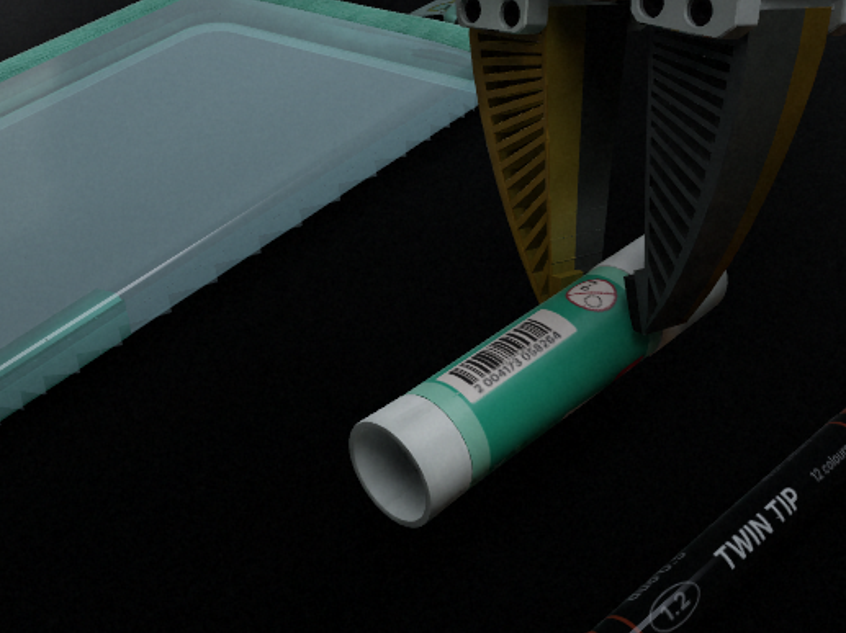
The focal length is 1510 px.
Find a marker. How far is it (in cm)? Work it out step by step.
Location: (697, 574)
Edges: (715, 520), (762, 569)
Apparent span = √((762 - 715)² + (569 - 520)²) = 68 px
Physical span ≈ 1.1 cm
Depth = focal length × physical span / apparent span = 1510 × 1.1 / 68 = 24.4 cm
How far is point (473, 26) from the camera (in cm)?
27.8
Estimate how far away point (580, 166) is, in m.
0.28
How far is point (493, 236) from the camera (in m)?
0.37
